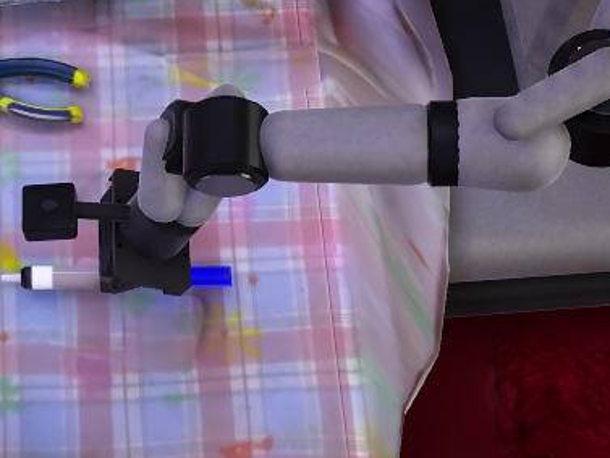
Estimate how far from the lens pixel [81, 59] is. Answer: Close to 1.67 meters.
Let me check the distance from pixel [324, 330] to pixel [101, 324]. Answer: Approximately 0.19 meters.
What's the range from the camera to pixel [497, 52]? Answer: Around 2.02 meters.
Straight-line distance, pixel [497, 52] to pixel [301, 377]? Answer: roughly 0.61 meters
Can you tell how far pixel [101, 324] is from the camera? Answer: It's roughly 1.55 meters from the lens.
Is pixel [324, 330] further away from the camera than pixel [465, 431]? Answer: No
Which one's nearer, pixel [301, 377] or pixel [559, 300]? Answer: Looks like pixel [301, 377].
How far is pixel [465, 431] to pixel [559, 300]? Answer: Around 0.18 meters.
